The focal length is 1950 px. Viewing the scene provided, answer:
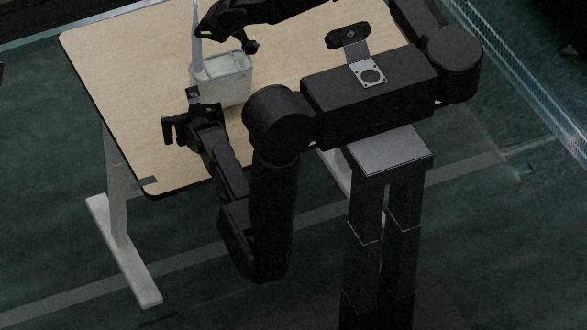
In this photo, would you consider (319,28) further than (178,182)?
Yes

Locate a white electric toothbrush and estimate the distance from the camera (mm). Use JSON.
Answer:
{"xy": [196, 58], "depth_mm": 4532}

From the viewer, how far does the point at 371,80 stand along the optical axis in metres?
3.96

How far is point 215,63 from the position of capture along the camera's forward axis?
4.65 metres

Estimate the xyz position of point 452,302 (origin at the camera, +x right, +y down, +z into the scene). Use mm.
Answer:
(388, 334, 4748)

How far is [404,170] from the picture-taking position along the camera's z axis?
3974mm

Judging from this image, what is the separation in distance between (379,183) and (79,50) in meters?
1.12

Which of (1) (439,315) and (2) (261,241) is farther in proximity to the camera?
(1) (439,315)

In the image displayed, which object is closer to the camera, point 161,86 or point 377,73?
point 377,73

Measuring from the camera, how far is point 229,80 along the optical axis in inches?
180.96

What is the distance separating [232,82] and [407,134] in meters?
0.71

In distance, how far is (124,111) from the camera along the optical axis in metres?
4.65

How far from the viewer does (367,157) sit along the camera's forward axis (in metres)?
3.97

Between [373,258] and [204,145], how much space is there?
462 mm

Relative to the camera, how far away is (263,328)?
4678 mm

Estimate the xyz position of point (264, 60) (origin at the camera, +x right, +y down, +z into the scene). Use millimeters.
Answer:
(-71, -257, 4781)

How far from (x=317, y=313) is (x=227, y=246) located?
570 millimetres

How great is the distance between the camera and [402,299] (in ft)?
14.12
